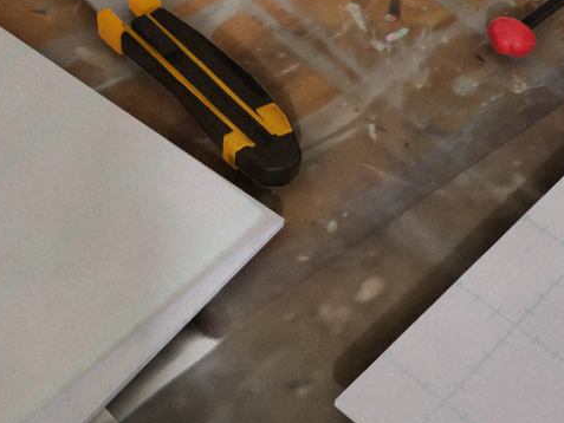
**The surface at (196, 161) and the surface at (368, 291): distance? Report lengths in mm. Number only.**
100

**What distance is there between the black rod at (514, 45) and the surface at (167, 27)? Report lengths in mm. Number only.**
177

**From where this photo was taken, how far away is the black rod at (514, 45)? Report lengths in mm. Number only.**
601

